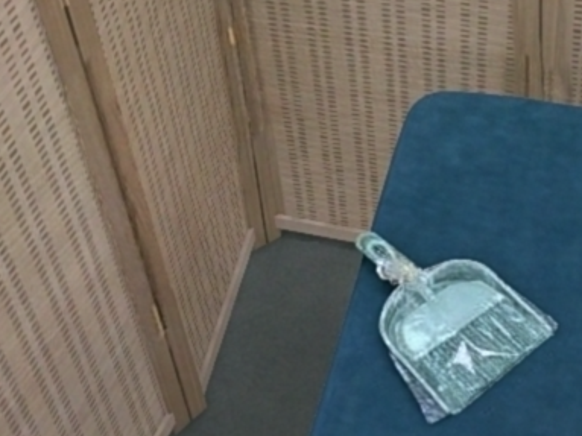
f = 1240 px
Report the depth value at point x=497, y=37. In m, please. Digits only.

1.79

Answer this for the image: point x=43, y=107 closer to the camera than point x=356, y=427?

Nope

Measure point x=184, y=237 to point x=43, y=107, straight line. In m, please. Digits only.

0.48

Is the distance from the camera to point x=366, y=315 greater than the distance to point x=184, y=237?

Nope

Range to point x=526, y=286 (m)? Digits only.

1.28

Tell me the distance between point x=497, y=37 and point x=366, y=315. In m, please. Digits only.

0.66

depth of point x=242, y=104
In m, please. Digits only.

2.06

